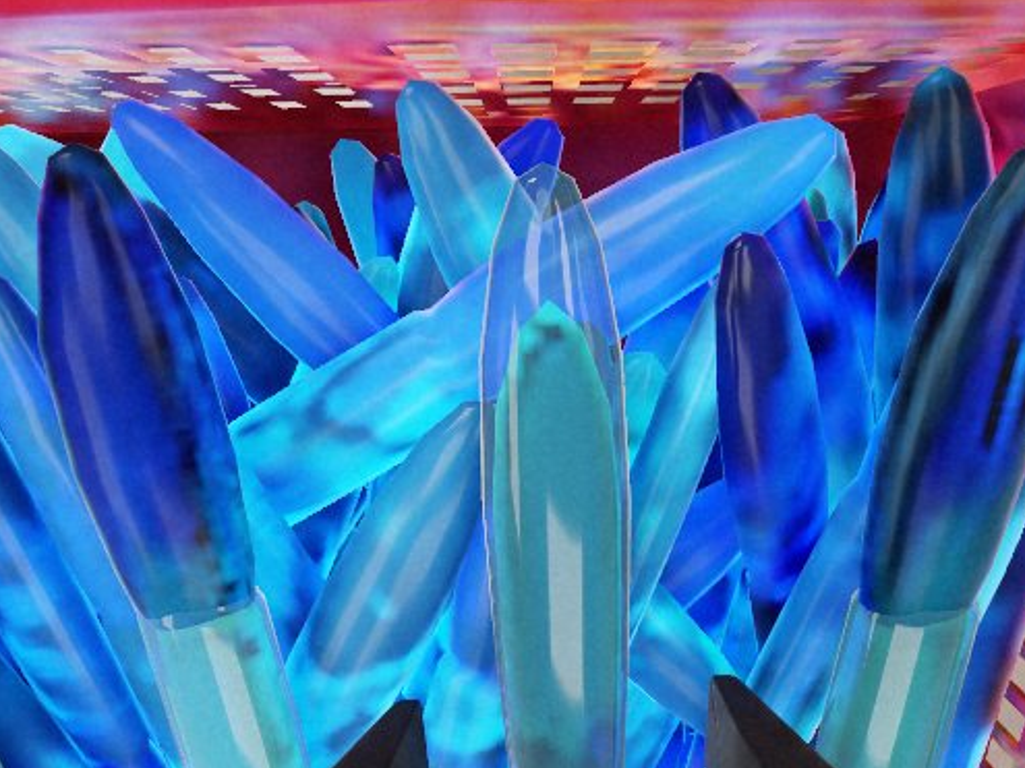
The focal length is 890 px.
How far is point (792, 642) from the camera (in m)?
0.117
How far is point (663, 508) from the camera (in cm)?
10.4
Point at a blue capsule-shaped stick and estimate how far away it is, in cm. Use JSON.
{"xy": [150, 470], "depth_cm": 9.1}
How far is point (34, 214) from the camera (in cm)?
9.6
